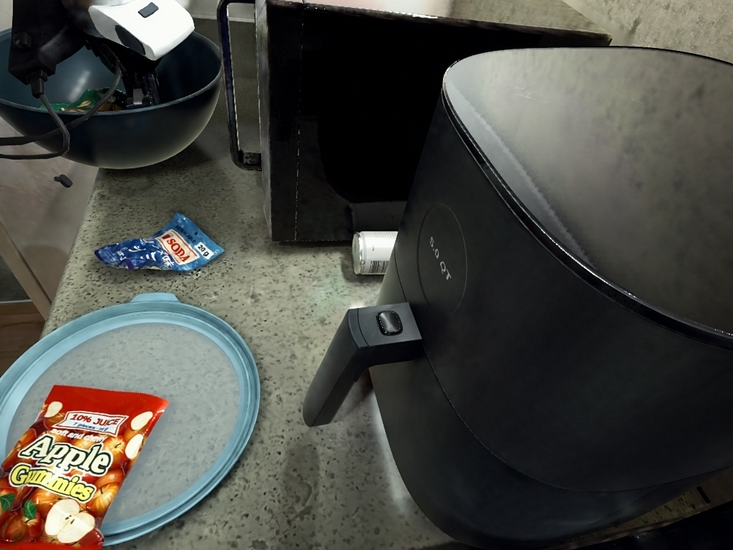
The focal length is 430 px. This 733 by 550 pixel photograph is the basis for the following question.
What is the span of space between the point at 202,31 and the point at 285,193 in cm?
50.7

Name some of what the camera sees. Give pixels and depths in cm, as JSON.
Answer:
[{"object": "black air fryer", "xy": [608, 276], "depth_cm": 15.5}, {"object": "blue snack bag", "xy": [180, 240], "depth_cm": 51.7}]

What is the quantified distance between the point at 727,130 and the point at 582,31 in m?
0.216

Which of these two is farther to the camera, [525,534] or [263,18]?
[263,18]

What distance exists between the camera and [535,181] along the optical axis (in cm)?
19.2

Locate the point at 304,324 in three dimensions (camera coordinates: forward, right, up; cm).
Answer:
(47.2, -6.8, -5.5)

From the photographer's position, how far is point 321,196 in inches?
18.98

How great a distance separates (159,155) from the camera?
0.568 m

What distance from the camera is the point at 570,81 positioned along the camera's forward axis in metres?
0.270

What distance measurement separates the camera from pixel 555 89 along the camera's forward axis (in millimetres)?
260

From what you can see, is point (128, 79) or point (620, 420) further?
point (128, 79)

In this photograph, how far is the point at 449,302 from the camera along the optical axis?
0.811 feet

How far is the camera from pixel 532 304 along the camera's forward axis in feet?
0.603

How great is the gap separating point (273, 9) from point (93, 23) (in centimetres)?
23.0

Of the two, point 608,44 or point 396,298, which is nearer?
point 396,298

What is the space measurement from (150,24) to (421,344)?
0.419 m

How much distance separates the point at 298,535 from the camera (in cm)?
33.7

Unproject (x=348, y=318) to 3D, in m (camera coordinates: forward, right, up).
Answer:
(0.293, -0.012, -0.030)
